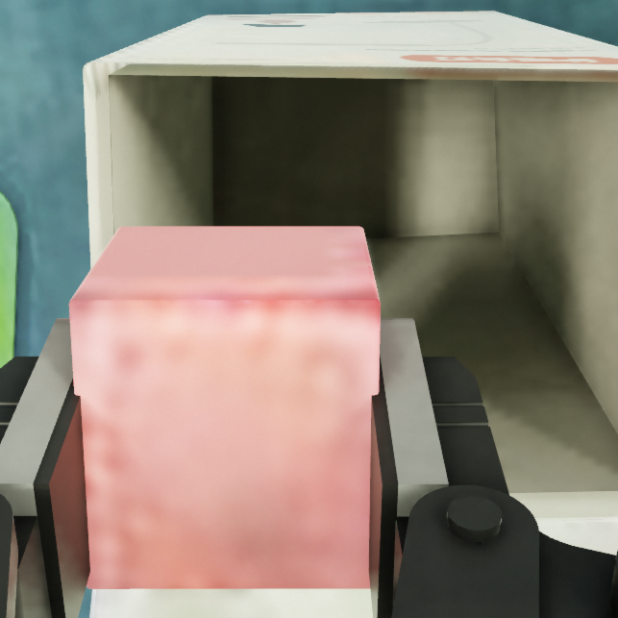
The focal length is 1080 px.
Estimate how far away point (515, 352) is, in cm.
27.0
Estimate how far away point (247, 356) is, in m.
0.120
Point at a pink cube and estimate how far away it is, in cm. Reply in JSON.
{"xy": [250, 382], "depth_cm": 12.1}
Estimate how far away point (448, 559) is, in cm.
9.6
